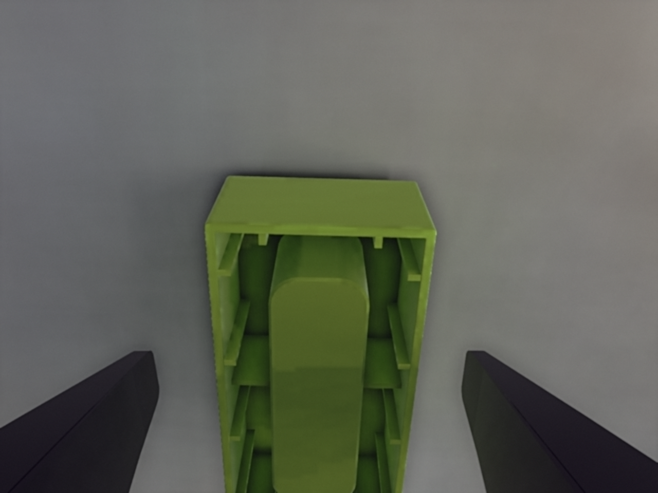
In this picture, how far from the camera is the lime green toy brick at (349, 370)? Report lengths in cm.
8.7 cm
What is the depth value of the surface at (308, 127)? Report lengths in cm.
9.4 cm
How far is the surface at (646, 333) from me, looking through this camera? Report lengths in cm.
11.3 cm
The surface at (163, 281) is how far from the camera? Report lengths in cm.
10.7 cm
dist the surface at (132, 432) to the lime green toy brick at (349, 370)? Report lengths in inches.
1.4 in
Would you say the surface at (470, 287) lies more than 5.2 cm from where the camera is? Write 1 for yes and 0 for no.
1
